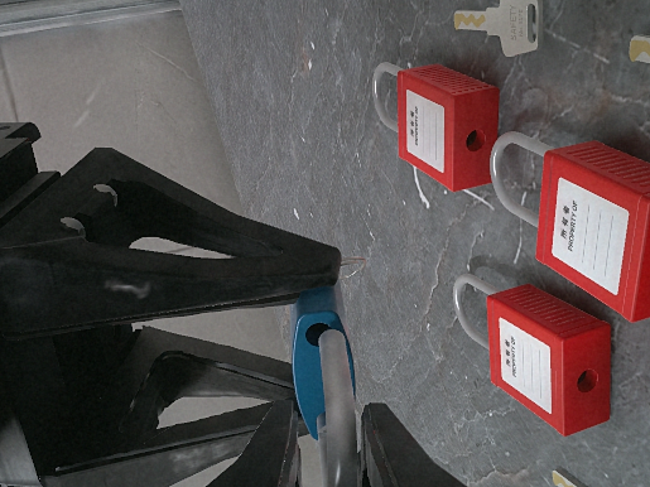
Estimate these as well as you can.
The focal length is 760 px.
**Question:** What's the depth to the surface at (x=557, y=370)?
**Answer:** 10.1 inches

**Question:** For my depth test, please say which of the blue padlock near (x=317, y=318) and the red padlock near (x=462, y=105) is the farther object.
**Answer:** the red padlock

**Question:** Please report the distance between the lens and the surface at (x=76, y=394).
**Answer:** 8.7 inches

